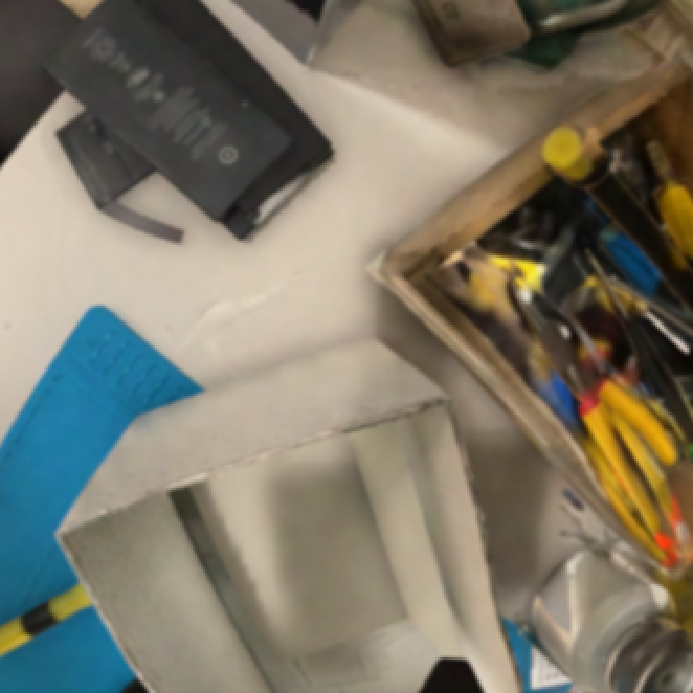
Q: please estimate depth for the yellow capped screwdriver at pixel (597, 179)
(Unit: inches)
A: around 5.7 in
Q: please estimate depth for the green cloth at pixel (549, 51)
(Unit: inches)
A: around 7.9 in
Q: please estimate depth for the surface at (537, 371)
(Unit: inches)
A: around 8.4 in
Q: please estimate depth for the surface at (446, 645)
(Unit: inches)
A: around 7.4 in
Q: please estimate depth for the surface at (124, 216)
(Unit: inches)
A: around 7.5 in
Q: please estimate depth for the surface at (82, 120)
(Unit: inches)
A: around 7.2 in
